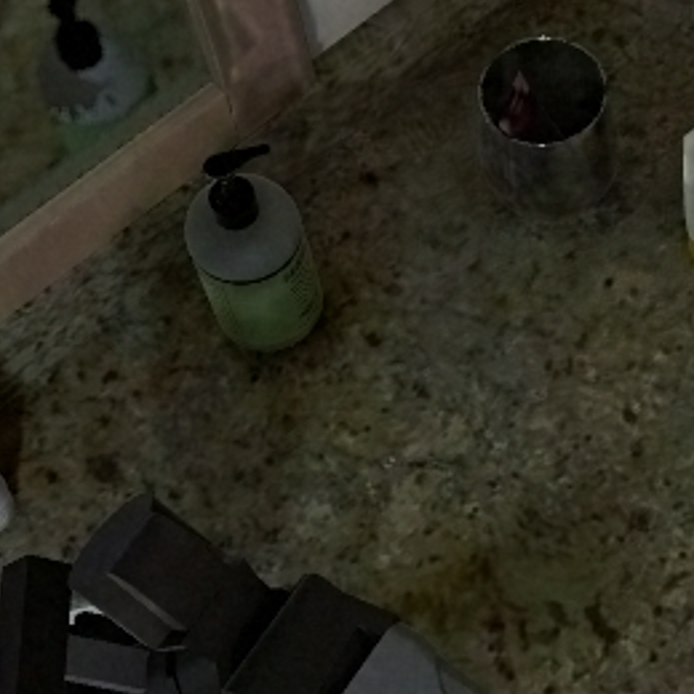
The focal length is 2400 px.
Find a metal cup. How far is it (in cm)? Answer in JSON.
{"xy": [561, 180], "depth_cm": 147.3}
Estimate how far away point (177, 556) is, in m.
1.10
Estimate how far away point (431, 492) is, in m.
1.45
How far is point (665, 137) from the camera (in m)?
1.57
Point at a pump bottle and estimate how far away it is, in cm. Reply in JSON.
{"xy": [252, 289], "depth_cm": 141.5}
